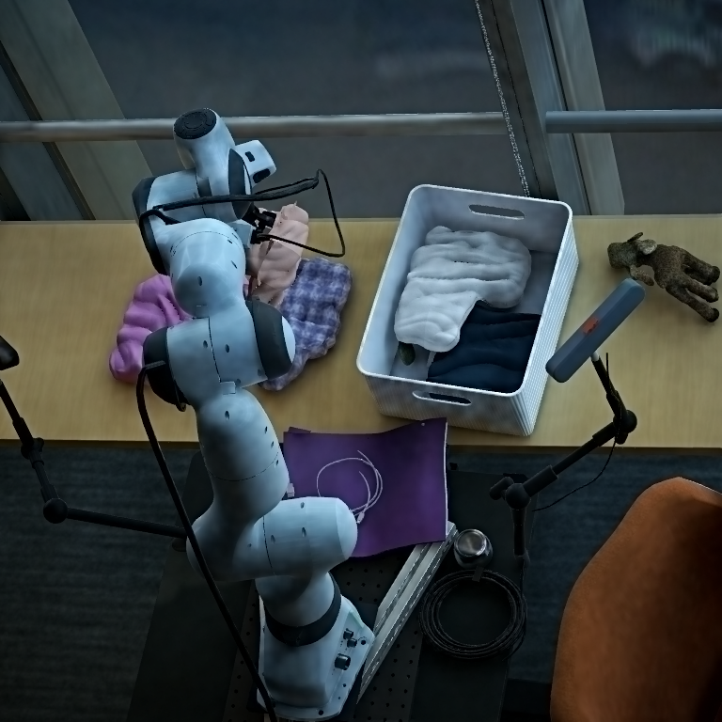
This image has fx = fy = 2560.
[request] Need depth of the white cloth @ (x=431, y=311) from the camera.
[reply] about 4.32 m
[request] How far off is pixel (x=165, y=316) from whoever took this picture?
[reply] about 4.51 m
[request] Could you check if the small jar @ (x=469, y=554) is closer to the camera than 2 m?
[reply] nope
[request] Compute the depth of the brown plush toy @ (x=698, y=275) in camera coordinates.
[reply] about 4.35 m
